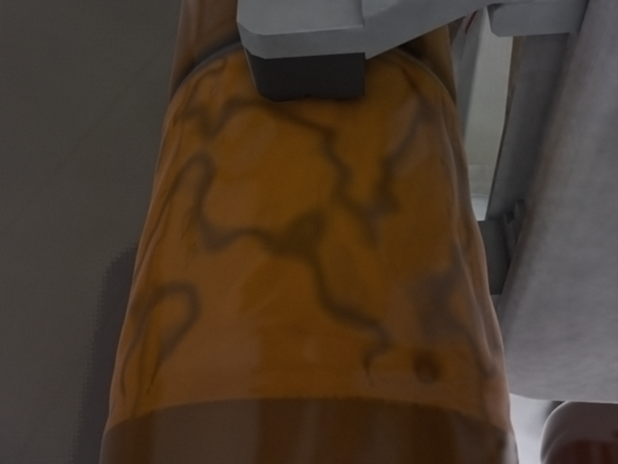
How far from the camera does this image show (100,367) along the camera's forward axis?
0.192 meters

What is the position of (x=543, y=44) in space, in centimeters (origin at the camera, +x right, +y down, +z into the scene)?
(4.2, -3.4, 12.2)

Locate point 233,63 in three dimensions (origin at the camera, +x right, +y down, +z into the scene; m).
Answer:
(-0.013, -0.028, 0.114)

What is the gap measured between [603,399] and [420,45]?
12.6cm

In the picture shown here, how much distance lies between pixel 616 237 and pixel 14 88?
20.4 centimetres

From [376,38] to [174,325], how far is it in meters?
0.048

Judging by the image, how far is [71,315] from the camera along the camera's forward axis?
7.77 inches

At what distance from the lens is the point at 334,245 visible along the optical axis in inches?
3.60

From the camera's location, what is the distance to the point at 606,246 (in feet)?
0.411

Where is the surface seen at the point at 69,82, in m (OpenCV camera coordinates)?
(-0.088, -0.055, 0.249)

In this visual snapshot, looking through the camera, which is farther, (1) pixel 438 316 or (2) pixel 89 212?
(2) pixel 89 212

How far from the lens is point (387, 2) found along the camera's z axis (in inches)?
3.53

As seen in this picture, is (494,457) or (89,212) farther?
(89,212)

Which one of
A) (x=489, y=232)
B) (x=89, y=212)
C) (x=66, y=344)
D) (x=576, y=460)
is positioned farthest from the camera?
(x=576, y=460)

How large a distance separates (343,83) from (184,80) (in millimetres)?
35

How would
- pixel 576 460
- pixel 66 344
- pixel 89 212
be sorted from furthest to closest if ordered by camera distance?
pixel 576 460
pixel 89 212
pixel 66 344

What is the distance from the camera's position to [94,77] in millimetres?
255

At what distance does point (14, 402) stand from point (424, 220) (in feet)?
0.431

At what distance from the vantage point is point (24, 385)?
0.182m

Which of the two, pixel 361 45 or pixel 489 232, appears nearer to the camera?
pixel 361 45

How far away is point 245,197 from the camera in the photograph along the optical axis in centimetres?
9.7

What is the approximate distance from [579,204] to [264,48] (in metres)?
0.059

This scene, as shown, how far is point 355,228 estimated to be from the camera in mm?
93
